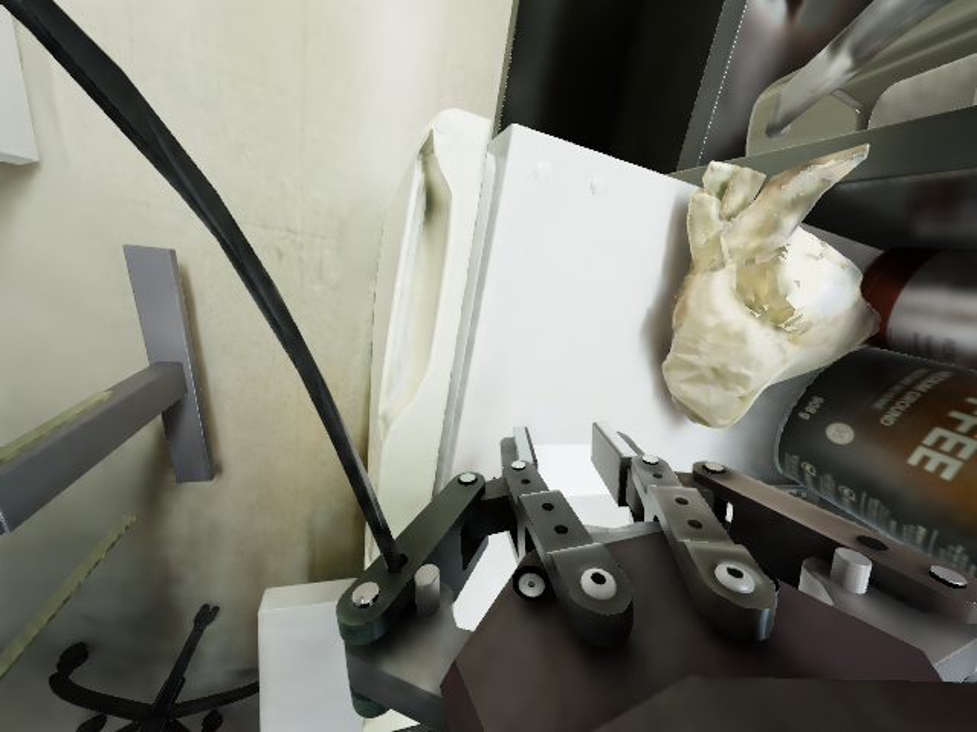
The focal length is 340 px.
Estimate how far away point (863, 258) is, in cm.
28.1
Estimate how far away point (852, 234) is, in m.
0.313
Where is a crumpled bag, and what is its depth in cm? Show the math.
Pixel: (767, 305)
Opposite edges: (676, 293), (860, 281)
Apparent size = sqrt((860 - 676)^2 + (293 - 281)^2) = 184 px
True size ≈ 11.2 cm
Distance = focal length * true size / apparent size = 340 * 11.2 / 184 = 20.7 cm
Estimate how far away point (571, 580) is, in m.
0.064
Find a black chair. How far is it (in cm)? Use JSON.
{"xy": [159, 714], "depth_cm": 106.7}
